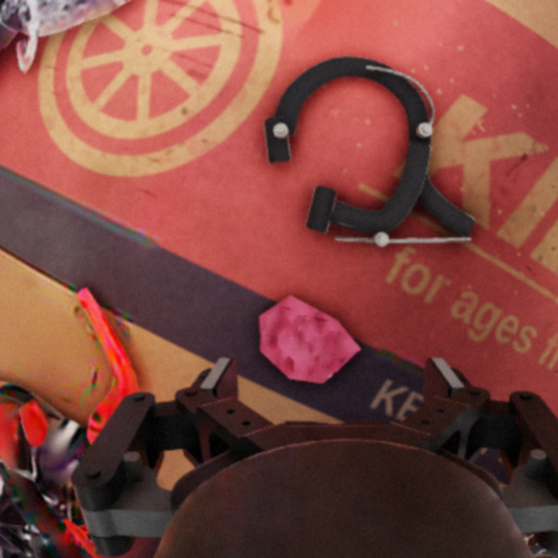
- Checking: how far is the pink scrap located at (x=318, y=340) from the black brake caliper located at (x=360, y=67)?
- 0.161m
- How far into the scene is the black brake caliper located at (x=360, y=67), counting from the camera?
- 0.221m
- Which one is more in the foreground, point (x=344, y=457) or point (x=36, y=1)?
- point (x=344, y=457)
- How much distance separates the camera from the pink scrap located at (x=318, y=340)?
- 0.246m
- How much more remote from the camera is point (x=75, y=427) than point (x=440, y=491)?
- 0.225m
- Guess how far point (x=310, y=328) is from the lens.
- 0.245m
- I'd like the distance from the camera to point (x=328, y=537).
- 0.042m
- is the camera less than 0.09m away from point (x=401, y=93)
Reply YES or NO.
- NO
